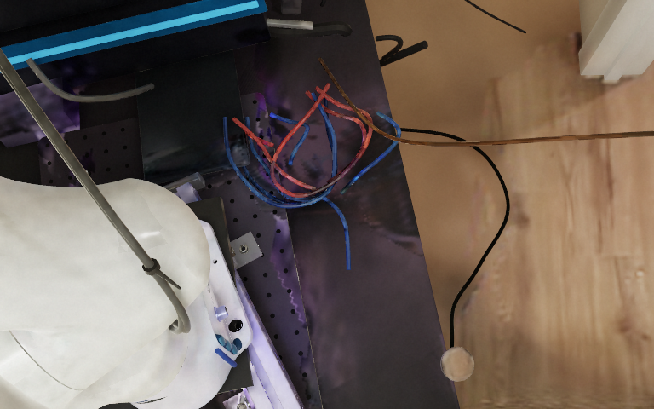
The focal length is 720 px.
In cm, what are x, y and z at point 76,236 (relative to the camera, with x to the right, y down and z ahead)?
(-14.8, 1.9, 42.8)

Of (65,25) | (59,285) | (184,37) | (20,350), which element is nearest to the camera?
(59,285)

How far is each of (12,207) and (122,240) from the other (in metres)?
0.072

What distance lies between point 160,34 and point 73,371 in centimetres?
49.4

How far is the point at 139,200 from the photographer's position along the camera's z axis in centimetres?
47.1

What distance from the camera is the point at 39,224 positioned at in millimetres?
410

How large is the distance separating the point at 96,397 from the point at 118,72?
51.5 cm

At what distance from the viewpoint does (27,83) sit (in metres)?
0.930

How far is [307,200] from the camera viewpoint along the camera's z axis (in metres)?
0.896

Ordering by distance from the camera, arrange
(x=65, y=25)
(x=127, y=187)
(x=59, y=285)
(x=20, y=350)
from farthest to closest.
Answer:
(x=65, y=25) > (x=127, y=187) > (x=20, y=350) > (x=59, y=285)

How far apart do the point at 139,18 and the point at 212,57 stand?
15.7 cm

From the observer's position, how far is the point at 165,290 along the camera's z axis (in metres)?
0.446

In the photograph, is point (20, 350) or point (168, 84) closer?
point (20, 350)

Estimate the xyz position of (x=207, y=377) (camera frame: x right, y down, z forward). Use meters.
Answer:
(-0.126, 0.181, 0.761)

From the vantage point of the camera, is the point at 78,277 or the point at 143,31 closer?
the point at 78,277

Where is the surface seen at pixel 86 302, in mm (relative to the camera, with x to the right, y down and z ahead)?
(-142, 58, 429)

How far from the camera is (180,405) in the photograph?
30.25 inches

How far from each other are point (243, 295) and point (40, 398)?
1.263 ft

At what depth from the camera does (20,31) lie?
82.9 cm

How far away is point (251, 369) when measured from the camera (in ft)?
2.675

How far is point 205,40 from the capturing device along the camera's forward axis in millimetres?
920

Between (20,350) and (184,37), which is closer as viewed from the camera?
(20,350)

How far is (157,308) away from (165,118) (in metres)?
0.507
